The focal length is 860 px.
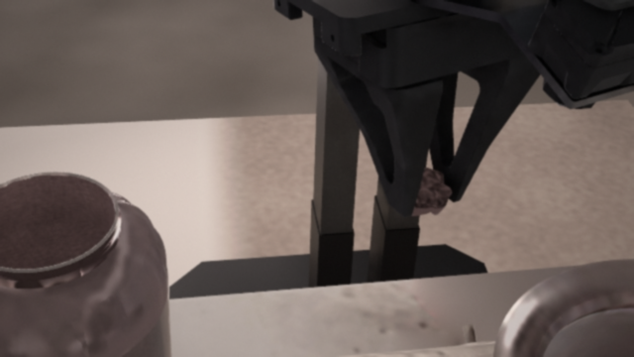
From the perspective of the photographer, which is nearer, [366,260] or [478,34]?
[478,34]

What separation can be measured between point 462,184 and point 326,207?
813 millimetres

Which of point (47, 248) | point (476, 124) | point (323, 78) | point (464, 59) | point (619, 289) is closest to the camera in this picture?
point (464, 59)

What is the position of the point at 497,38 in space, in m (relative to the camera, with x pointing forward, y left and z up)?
(0.310, -0.065, 0.050)

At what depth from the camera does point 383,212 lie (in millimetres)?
1224

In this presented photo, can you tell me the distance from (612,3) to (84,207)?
47.2 centimetres

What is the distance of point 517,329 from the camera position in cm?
37.6

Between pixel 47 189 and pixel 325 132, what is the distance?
517 millimetres

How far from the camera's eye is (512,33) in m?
0.263

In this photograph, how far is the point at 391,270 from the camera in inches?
49.54

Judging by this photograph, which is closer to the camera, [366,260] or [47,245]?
[47,245]

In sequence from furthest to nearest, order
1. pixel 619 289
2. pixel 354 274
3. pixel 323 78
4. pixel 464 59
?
pixel 354 274 > pixel 323 78 > pixel 619 289 > pixel 464 59

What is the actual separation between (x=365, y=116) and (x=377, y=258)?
93.6cm

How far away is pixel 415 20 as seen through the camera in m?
0.290

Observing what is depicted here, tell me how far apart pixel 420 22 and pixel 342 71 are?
2.40 inches

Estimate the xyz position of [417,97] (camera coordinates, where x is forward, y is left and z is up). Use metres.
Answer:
(0.303, -0.035, 0.028)

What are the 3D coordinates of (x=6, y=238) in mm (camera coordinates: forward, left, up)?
(618, 223, -43)

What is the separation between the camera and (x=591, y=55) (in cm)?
23.3

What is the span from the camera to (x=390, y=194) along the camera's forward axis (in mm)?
364

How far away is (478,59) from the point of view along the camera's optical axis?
30.8 centimetres

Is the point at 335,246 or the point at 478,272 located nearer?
the point at 335,246

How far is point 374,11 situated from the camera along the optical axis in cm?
28.4

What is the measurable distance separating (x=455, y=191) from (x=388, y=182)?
3.0 cm
